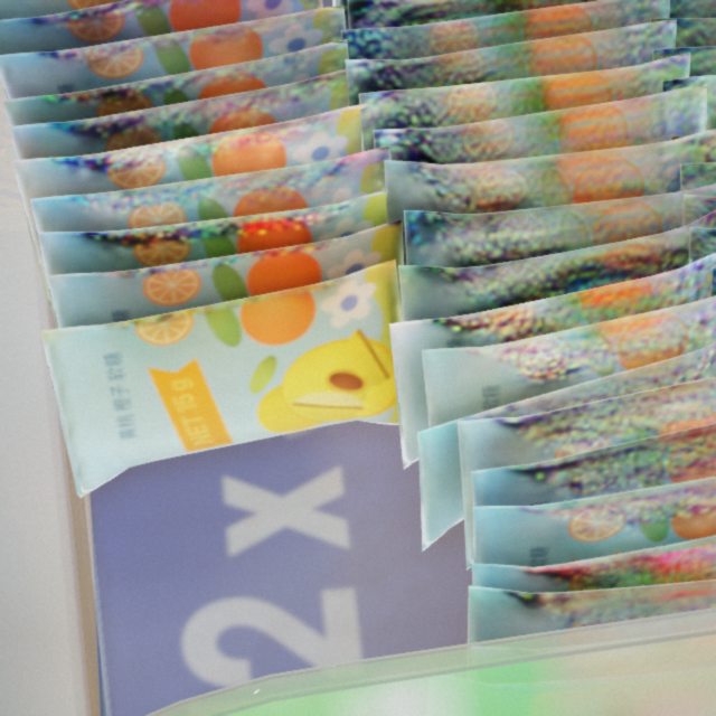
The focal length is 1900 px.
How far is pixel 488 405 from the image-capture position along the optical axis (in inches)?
18.10

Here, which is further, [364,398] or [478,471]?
[364,398]

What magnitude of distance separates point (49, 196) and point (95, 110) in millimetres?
25

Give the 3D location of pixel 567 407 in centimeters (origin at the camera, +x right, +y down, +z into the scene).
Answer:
(4.9, 1.2, 43.9)

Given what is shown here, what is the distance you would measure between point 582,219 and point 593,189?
0.39 inches

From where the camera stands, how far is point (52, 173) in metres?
0.47

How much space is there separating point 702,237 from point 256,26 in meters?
0.13

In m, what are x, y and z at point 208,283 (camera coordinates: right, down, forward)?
(-0.037, -0.018, 0.468)

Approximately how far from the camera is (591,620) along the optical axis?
1.420ft

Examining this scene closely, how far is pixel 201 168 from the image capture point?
0.48m

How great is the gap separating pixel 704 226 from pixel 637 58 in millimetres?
52

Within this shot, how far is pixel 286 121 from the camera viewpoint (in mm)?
476

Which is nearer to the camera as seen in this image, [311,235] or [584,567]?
[584,567]

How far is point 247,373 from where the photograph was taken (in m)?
0.47

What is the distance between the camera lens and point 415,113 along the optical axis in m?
0.48

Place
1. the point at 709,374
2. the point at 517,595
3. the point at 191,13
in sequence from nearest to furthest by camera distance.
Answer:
the point at 517,595 < the point at 709,374 < the point at 191,13

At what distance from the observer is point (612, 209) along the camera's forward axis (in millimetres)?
470
